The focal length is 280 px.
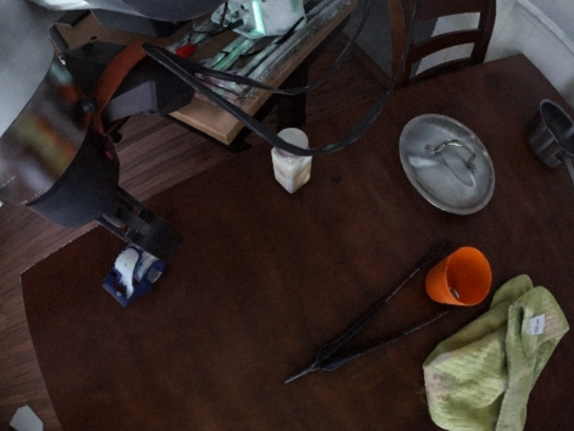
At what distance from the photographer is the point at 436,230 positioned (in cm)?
41.4

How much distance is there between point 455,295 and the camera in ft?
0.901

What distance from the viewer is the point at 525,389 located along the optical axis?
0.268m

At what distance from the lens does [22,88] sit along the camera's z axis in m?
0.076

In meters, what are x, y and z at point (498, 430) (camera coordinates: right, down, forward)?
(0.315, 0.322, 0.252)

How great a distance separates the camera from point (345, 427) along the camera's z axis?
320 millimetres

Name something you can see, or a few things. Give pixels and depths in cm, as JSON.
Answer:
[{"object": "spice jar", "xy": [299, 169], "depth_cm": 38.3}, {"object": "steel pot lid", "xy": [435, 165], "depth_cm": 40.8}, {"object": "light green towel", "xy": [512, 348], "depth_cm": 29.8}, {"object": "steel saucepan", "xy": [550, 116], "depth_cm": 45.1}, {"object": "orange cup", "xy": [462, 272], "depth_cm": 36.3}]

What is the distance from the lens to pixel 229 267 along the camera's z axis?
1.324ft

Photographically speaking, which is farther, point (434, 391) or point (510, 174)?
point (510, 174)

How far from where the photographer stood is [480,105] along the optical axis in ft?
1.664

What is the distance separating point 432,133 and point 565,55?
687 millimetres

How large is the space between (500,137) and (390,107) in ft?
0.869

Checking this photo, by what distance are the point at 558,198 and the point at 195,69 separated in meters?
0.719

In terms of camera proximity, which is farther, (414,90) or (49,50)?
(414,90)

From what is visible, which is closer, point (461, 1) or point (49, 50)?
point (49, 50)

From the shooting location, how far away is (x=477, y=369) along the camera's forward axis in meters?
0.301

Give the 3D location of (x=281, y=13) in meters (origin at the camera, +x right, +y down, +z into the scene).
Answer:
(-0.010, -0.401, 0.465)

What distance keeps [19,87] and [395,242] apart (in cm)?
44.8
